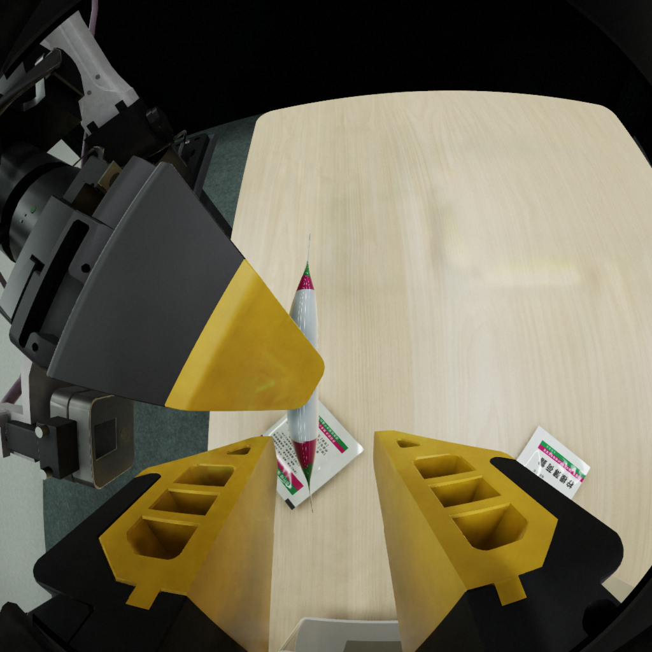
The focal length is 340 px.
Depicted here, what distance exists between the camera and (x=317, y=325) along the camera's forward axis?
0.326ft

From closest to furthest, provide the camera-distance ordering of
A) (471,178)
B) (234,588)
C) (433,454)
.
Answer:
(234,588) < (433,454) < (471,178)

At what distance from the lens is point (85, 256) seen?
69mm

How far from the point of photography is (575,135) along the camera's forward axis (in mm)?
331

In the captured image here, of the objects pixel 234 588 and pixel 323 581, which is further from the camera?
pixel 323 581

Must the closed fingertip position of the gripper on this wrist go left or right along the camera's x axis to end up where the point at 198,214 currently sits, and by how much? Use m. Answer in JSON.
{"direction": "left", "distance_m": 0.027}

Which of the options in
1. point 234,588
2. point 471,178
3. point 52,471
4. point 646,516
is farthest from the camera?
point 471,178

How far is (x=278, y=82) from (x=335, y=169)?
110.9cm

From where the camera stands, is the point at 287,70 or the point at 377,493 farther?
the point at 287,70

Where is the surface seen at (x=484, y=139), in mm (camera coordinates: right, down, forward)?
(202, -237, 352)

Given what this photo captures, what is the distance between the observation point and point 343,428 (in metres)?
0.273

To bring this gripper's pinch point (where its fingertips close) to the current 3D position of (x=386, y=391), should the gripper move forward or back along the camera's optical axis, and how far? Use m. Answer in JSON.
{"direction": "forward", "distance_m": 0.188}

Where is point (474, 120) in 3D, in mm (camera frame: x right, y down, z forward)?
(200, -277, 367)

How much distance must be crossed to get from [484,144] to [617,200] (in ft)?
0.619

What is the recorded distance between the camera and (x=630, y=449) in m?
0.208

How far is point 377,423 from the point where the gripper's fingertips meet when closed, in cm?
19.1

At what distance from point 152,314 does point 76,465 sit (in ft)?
0.309

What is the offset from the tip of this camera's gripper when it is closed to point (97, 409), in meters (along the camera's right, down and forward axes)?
(-0.093, -0.001, 0.022)

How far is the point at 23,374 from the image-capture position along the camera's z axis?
0.312ft

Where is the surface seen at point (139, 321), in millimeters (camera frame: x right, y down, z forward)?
(-40, -1, 65)

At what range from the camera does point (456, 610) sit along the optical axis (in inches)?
1.18

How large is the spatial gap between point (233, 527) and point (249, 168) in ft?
1.452

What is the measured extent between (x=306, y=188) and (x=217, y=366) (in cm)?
35.0

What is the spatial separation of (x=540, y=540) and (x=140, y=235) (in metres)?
0.093

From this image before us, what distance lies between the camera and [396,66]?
1038 mm

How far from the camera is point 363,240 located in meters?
0.334

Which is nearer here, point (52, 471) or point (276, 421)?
point (52, 471)
